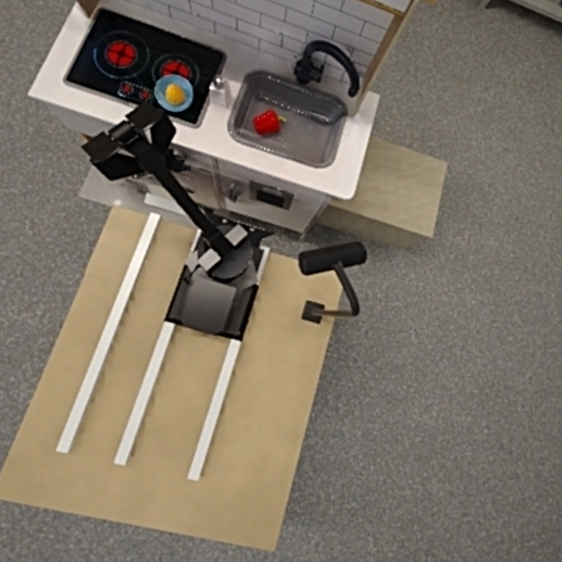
[request] What's the distance to the blue bowl located at (161, 87) from the camera position? Report lengths in m. Number only.
[reply] 0.82
[request] what is distance of the spot at pixel (199, 27) to the camera
Report lengths in m. Number only.
[reply] 0.85
[request] Estimate the real-world distance between the spot at pixel (416, 348) and the blue bowl located at (161, 87). Report lengths in m. Number only.
[reply] 1.20
